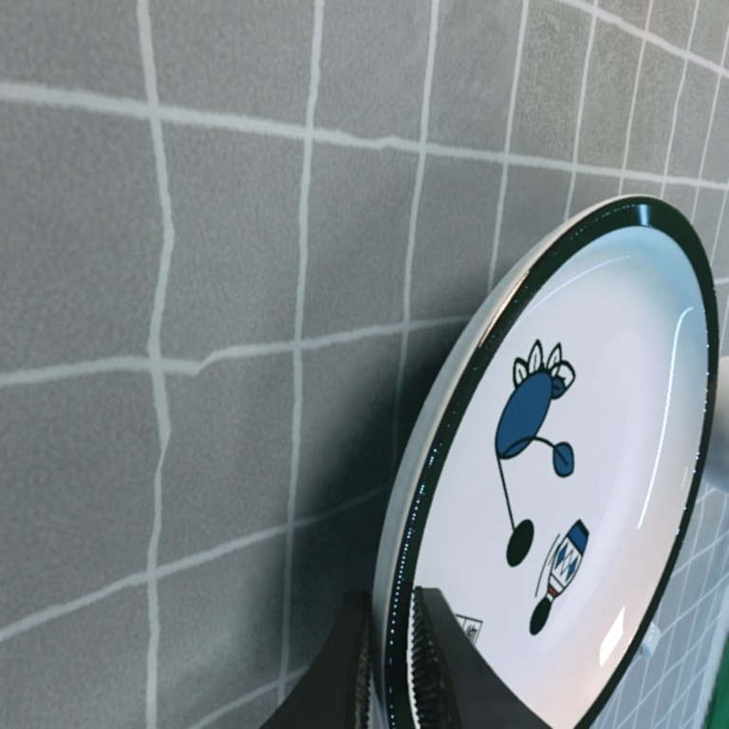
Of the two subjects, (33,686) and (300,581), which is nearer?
(33,686)

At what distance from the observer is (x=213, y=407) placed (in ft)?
0.482

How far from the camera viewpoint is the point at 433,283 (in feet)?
0.624

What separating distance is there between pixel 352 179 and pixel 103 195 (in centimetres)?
6.0

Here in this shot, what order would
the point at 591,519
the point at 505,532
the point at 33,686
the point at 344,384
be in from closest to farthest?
the point at 33,686, the point at 344,384, the point at 505,532, the point at 591,519

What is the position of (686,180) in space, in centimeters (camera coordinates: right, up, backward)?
(14.1, 8.0, -29.5)

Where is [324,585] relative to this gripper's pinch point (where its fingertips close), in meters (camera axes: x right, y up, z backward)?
(-0.017, 0.002, -0.029)

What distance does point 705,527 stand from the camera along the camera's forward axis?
451 millimetres

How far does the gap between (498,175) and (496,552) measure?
112 mm

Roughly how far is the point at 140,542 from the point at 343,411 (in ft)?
0.194

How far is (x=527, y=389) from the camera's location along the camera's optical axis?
19.3cm

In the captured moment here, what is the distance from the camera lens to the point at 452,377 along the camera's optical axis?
5.56 inches

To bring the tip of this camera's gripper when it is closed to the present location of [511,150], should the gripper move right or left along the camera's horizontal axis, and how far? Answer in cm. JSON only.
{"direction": "right", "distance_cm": 3.7}

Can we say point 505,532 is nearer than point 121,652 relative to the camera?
No

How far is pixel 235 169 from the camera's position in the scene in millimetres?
137

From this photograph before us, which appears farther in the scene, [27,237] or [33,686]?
[33,686]

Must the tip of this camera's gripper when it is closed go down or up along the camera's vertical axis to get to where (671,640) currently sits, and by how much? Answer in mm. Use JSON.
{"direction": "down", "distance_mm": 128}

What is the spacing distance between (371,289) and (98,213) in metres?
0.073

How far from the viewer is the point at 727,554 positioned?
50.8 cm

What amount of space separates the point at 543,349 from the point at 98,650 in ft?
0.446

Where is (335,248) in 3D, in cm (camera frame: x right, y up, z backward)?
(-0.7, 2.8, -16.1)

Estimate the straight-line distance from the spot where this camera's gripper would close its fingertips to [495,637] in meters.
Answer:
0.069

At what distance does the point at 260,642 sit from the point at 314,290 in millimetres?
93

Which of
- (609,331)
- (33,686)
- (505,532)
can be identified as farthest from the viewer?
(609,331)

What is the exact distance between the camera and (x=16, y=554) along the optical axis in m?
0.124

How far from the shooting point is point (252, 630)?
172 millimetres

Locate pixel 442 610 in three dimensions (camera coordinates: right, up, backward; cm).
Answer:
(1.7, -5.2, -14.2)
